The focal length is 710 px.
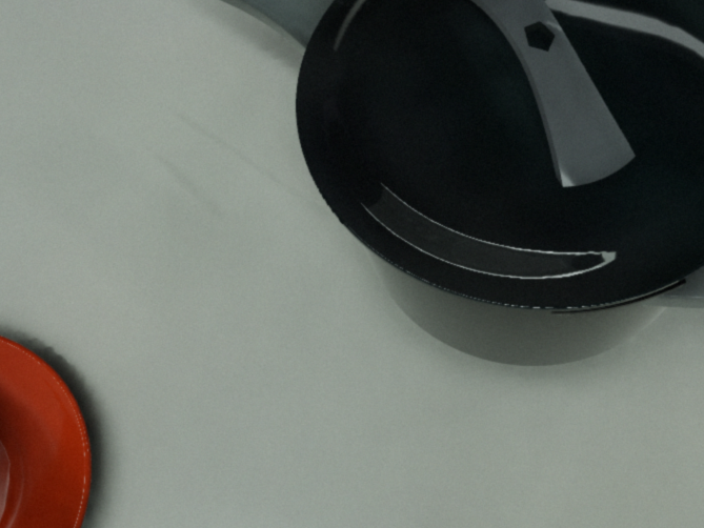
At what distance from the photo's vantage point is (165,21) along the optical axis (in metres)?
0.282

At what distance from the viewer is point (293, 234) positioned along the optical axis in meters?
0.249

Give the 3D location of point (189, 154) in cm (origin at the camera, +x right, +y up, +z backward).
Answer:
(-5.8, 4.0, -26.1)

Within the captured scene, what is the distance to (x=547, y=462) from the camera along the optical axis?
0.219 metres

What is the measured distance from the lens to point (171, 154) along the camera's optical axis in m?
0.261

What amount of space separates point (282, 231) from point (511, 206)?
12.0 centimetres

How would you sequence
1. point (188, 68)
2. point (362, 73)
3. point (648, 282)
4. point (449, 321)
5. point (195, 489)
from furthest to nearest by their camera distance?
point (188, 68) → point (195, 489) → point (449, 321) → point (362, 73) → point (648, 282)

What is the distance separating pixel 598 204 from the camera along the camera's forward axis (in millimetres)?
142

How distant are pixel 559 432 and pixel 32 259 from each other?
185 millimetres

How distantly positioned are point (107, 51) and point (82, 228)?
74 mm

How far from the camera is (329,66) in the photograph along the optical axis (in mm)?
169

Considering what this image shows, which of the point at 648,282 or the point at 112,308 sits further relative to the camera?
the point at 112,308

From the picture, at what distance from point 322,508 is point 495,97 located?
13.4 centimetres

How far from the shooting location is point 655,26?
0.157 meters

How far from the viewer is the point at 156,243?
0.817 feet

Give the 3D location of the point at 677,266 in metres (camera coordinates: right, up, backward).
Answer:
(0.066, -0.001, -0.139)

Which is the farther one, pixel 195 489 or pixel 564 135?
pixel 195 489
